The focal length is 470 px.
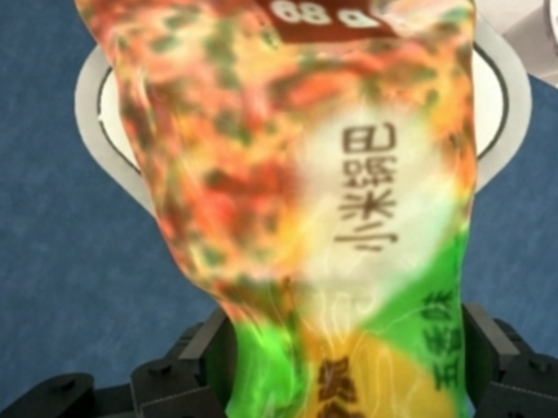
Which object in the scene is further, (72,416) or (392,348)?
(392,348)

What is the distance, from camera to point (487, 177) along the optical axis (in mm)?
169

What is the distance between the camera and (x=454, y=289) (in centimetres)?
12.8

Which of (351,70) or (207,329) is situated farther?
(207,329)

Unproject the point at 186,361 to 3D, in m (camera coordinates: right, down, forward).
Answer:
(-0.021, 0.036, 0.116)

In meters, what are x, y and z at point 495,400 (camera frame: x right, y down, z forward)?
(0.037, 0.033, 0.078)

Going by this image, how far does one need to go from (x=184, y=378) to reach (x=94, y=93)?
12.4cm

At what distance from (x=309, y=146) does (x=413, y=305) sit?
2.13 inches

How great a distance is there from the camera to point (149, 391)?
3.95 inches

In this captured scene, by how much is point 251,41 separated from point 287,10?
0.017m

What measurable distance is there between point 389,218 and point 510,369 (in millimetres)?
43

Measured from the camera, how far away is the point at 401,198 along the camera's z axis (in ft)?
0.377

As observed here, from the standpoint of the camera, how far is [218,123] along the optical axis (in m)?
0.119

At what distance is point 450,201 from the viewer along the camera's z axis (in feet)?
0.376

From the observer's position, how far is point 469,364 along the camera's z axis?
12.6 centimetres

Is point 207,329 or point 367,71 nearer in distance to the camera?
point 367,71

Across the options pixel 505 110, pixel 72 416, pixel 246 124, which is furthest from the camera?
pixel 505 110

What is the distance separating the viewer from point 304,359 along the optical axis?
0.125m

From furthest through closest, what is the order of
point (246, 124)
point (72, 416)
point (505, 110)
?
point (505, 110) → point (246, 124) → point (72, 416)

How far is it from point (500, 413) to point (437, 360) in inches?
2.03

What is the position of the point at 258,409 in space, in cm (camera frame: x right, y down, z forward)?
(-0.5, 5.3, 12.7)

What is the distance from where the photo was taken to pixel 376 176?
113mm

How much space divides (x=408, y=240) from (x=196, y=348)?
0.059 m
